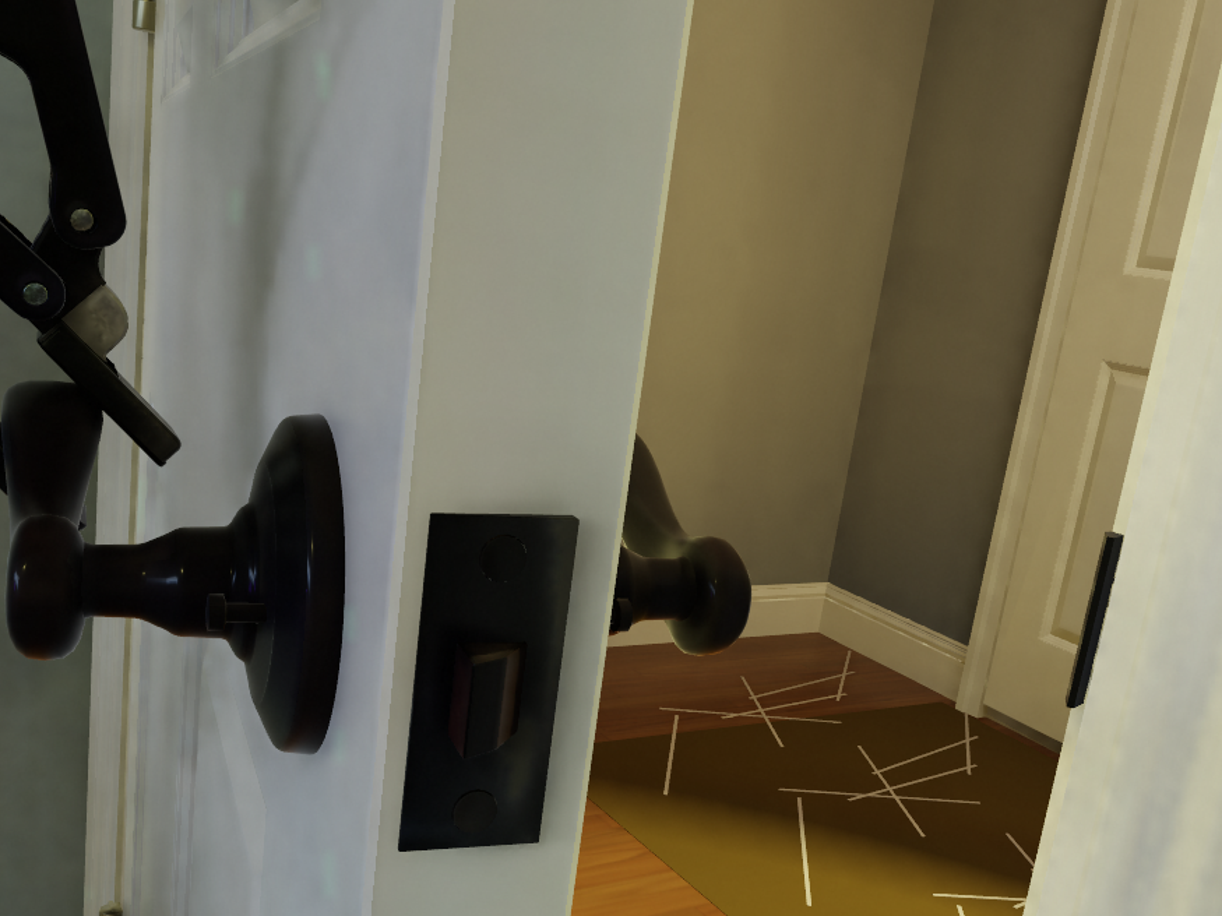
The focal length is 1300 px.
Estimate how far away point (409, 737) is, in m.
0.200
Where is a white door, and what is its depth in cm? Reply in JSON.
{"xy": [359, 686], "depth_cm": 21.0}
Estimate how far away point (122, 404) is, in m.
0.291
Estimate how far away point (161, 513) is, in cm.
73.6
